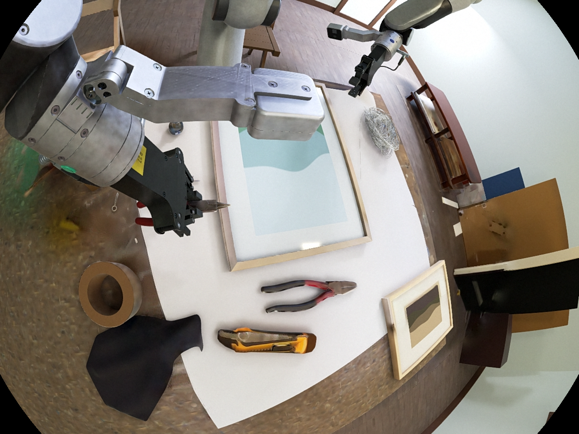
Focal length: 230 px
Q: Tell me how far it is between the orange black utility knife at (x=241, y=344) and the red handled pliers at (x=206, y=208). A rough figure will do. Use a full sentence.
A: The estimated distance from the red handled pliers at (x=206, y=208) to the orange black utility knife at (x=241, y=344) is 20 cm.
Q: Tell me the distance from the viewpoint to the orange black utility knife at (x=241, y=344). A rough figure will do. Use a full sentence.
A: The depth of the orange black utility knife at (x=241, y=344) is 28 cm.
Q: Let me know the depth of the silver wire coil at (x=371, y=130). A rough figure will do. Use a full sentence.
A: The silver wire coil at (x=371, y=130) has a depth from the camera of 51 cm.
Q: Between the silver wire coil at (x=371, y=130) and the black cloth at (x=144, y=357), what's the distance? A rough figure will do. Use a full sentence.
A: Measured in 3D, the distance from the silver wire coil at (x=371, y=130) to the black cloth at (x=144, y=357) is 64 cm.
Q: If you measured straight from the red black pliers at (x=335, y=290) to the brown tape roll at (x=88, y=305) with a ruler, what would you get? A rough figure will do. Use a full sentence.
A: Measured in 3D, the distance from the red black pliers at (x=335, y=290) to the brown tape roll at (x=88, y=305) is 38 cm.
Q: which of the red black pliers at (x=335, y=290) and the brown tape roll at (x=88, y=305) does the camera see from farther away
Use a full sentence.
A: Given the red black pliers at (x=335, y=290) and the brown tape roll at (x=88, y=305), the farther one from the lens is the red black pliers.
